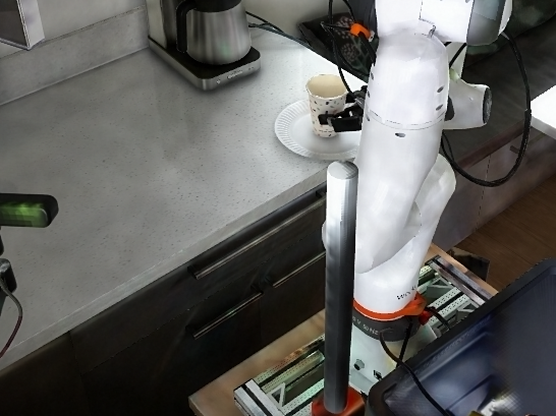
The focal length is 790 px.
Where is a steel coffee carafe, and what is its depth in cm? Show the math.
Pixel: (200, 30)
Opposite edges: (176, 26), (246, 15)
Span in pixels = √((246 - 176)² + (26 - 15)²) = 71 px
True span ≈ 16.5 cm
Depth = focal length · true span / span in pixels = 790 · 16.5 / 71 = 183.6 cm
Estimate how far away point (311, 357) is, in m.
1.37
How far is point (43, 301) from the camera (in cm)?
130.3
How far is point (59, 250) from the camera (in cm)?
139.6
